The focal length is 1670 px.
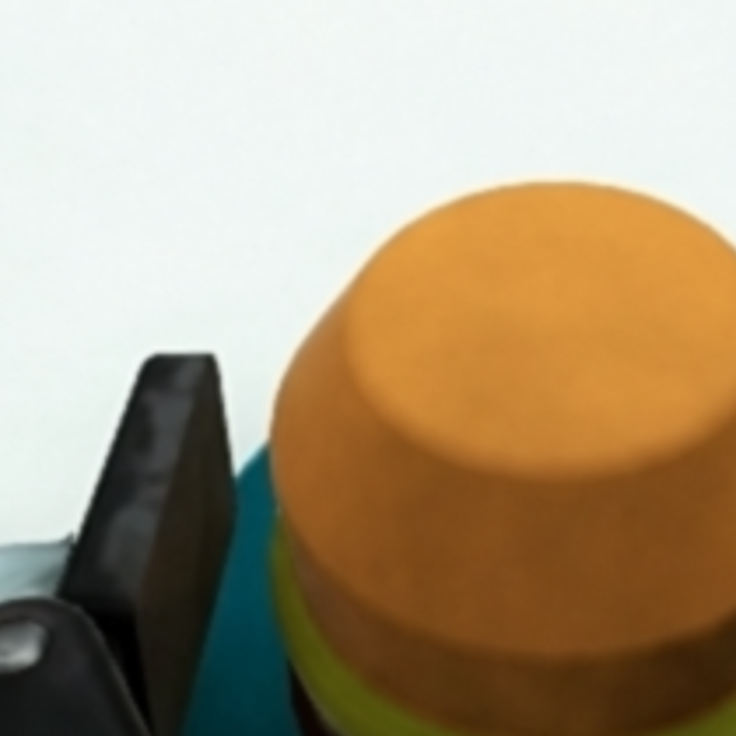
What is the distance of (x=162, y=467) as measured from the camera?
0.482 feet

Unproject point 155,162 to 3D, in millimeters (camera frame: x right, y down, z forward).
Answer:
(-32, -31, 256)

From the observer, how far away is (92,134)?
0.861 feet

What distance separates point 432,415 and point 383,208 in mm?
120

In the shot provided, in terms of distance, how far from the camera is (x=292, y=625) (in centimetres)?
14.9

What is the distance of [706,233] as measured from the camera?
14.0cm

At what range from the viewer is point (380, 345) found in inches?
5.25

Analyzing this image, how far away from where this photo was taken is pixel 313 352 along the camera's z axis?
0.142 metres

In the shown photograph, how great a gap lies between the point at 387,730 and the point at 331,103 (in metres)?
0.143

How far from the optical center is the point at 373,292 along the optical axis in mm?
138

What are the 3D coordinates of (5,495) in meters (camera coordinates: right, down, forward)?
(-0.044, 0.015, 0.211)

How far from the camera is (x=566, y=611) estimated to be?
126 mm
